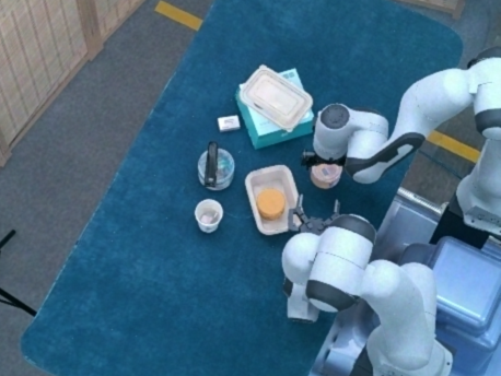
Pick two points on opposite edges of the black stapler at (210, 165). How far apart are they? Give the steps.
Physical size ≈ 12.3 cm
Edge pixels: (209, 186), (213, 141)
Size in pixels = √((213 - 209)² + (186 - 141)²) = 45 px
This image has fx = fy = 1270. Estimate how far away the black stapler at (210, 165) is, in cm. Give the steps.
Depth = focal length · physical size / size in pixels = 1270 · 12.3 / 45 = 347.1 cm
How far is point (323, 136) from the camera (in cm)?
311.8
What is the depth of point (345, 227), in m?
2.748
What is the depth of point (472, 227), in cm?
350.1
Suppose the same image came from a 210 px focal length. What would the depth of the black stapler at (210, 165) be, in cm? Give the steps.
Depth = focal length · physical size / size in pixels = 210 · 12.3 / 45 = 57.4 cm
